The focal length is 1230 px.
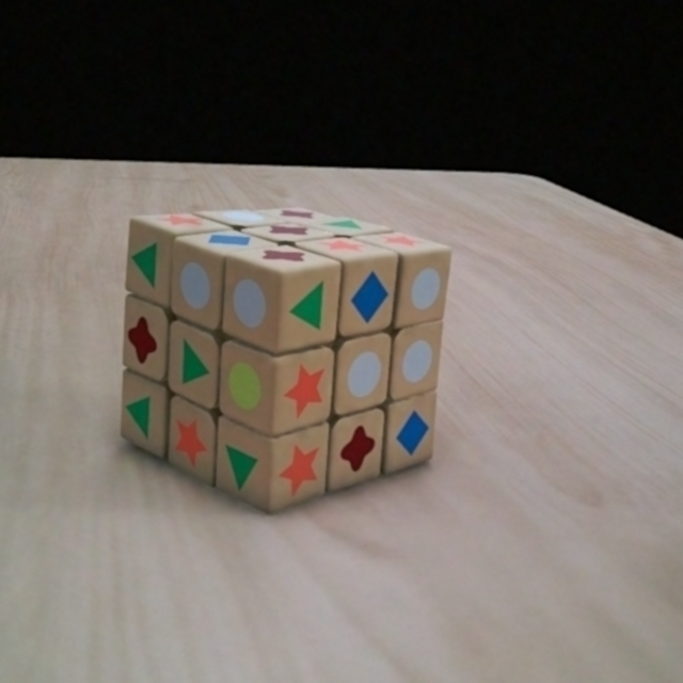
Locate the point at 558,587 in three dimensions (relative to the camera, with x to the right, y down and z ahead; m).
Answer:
(0.044, 0.050, 0.251)

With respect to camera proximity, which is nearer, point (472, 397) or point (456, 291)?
point (472, 397)

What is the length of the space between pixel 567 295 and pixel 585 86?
51.37 inches

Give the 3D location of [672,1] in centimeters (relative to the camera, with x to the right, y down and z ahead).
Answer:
(45.4, -46.6, 169.0)

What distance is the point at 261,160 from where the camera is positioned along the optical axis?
1.762 meters

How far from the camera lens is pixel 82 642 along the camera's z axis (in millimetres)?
219

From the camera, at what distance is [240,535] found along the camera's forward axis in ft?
0.873

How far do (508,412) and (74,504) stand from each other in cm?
13.6

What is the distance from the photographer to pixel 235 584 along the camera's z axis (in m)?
0.244

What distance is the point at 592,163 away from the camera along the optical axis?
1762 millimetres

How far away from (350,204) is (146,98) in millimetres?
1132

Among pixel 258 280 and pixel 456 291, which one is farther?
pixel 456 291

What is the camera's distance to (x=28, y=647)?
217mm

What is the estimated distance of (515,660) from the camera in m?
0.222

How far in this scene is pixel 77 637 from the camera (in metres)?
0.221

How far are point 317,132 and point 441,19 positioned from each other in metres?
0.235

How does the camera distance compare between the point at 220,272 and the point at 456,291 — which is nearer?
the point at 220,272
